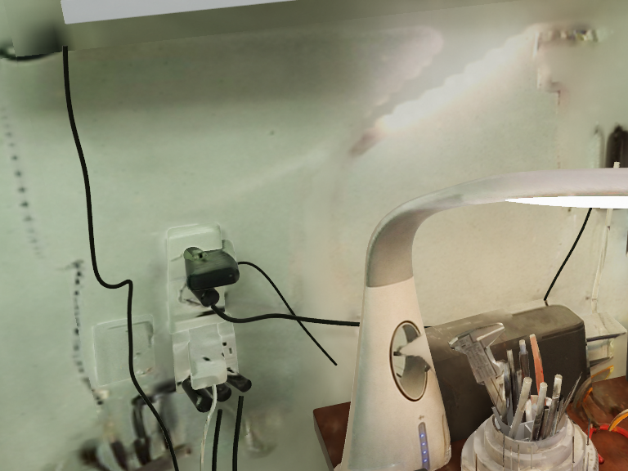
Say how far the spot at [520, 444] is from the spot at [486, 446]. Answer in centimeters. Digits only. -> 5.3
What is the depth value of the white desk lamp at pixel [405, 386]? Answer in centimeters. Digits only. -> 103.7
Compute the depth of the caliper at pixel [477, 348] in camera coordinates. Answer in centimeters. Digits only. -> 97.9
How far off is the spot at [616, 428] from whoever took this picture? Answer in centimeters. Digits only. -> 112.8
